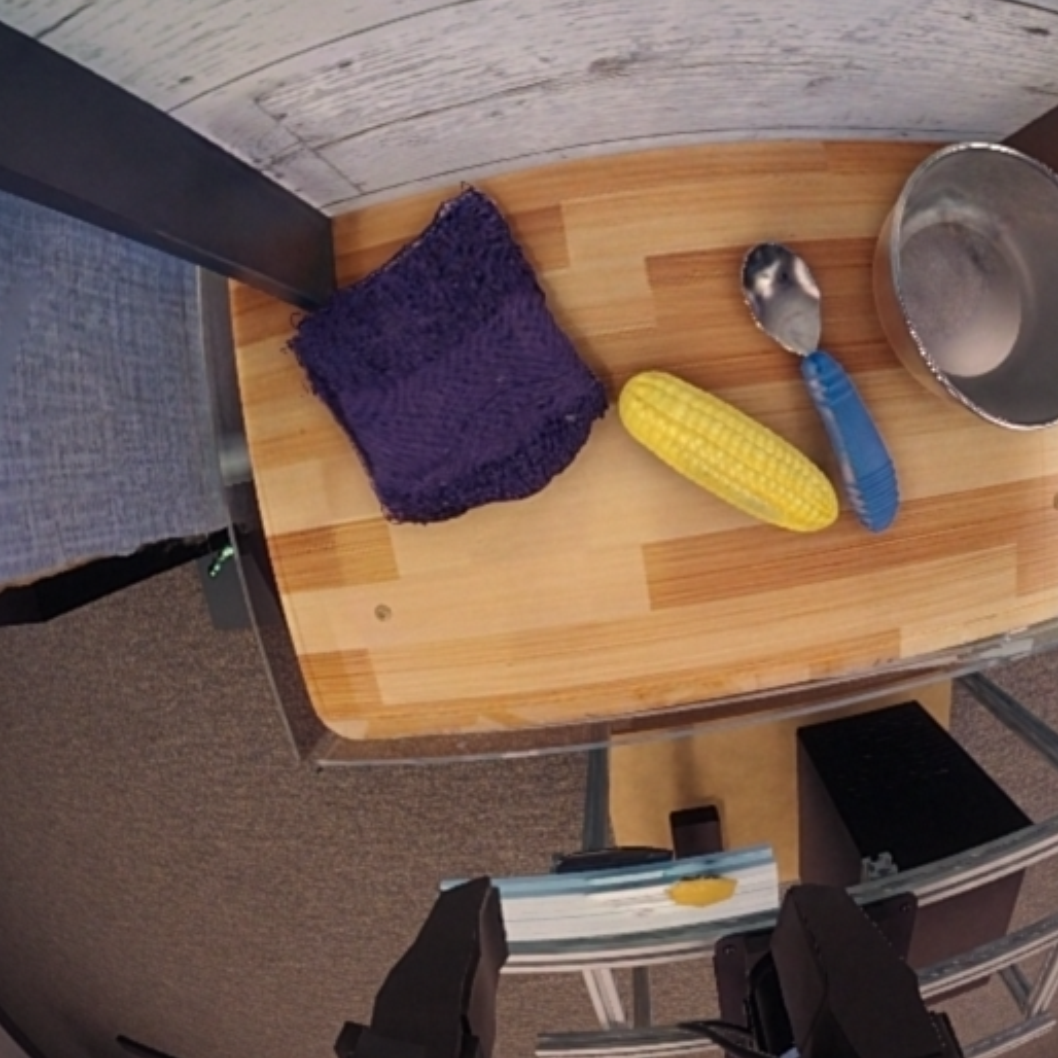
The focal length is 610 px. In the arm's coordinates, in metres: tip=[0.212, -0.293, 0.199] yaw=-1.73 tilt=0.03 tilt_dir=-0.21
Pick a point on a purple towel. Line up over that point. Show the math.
Purple towel: at (406, 338)
Going straight down, the gripper lands at: (632, 648)
Gap right in the picture ≈ -0.088 m
Gap up in the picture ≈ 0.132 m
Picture right, in the arm's axes = (cos(yaw), sin(yaw)) = (cos(-1.73), sin(-1.73)) = (-0.159, -0.987)
Picture up, in the arm's axes = (-sin(yaw), cos(yaw)) = (0.987, -0.159)
Move = gap right * picture right + gap up * picture up = -0.088 * (-0.159, -0.987) + 0.132 * (0.987, -0.159) = (0.144, 0.066) m
Goal = tip + move = (0.212, -0.293) + (0.144, 0.066) = (0.356, -0.227) m
Length of the move = sqrt(0.144^2 + 0.066^2) = 0.158 m
Lined up to begin with (within 0.02 m)? 0.158 >= 0.02, so no
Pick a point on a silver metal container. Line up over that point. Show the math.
Silver metal container: at (993, 293)
Going straight down, the gripper lands at: (632, 648)
Gap right in the picture ≈ 0.168 m
Gap up in the picture ≈ 0.163 m
Picture right, in the arm's axes = (cos(yaw), sin(yaw)) = (cos(-1.73), sin(-1.73)) = (-0.159, -0.987)
Picture up, in the arm's axes = (-sin(yaw), cos(yaw)) = (0.987, -0.159)
Move = gap right * picture right + gap up * picture up = 0.168 * (-0.159, -0.987) + 0.163 * (0.987, -0.159) = (0.134, -0.192) m
Goal = tip + move = (0.212, -0.293) + (0.134, -0.192) = (0.346, -0.485) m
Length of the move = sqrt(0.134^2 + (-0.192)^2) = 0.234 m
Lined up to begin with (within 0.02 m)? 0.234 >= 0.02, so no
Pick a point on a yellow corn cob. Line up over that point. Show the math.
Yellow corn cob: at (739, 453)
Going straight down, the gripper lands at: (632, 648)
Gap right in the picture ≈ 0.038 m
Gap up in the picture ≈ 0.087 m
Picture right, in the arm's axes = (cos(yaw), sin(yaw)) = (cos(-1.73), sin(-1.73)) = (-0.159, -0.987)
Picture up, in the arm's axes = (-sin(yaw), cos(yaw)) = (0.987, -0.159)
Move = gap right * picture right + gap up * picture up = 0.038 * (-0.159, -0.987) + 0.087 * (0.987, -0.159) = (0.080, -0.051) m
Goal = tip + move = (0.212, -0.293) + (0.080, -0.051) = (0.292, -0.344) m
Length of the move = sqrt(0.080^2 + (-0.051)^2) = 0.095 m
Lined up to begin with (within 0.02 m)? 0.095 >= 0.02, so no
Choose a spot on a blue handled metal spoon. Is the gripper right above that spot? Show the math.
Blue handled metal spoon: at (774, 285)
Going straight down, the gripper lands at: (632, 648)
Gap right in the picture ≈ 0.058 m
Gap up in the picture ≈ 0.155 m
Picture right, in the arm's axes = (cos(yaw), sin(yaw)) = (cos(-1.73), sin(-1.73)) = (-0.159, -0.987)
Picture up, in the arm's axes = (-sin(yaw), cos(yaw)) = (0.987, -0.159)
Move = gap right * picture right + gap up * picture up = 0.058 * (-0.159, -0.987) + 0.155 * (0.987, -0.159) = (0.144, -0.082) m
Goal = tip + move = (0.212, -0.293) + (0.144, -0.082) = (0.356, -0.375) m
Length of the move = sqrt(0.144^2 + (-0.082)^2) = 0.166 m
Lined up (within 0.02 m)? 0.166 >= 0.02, so no
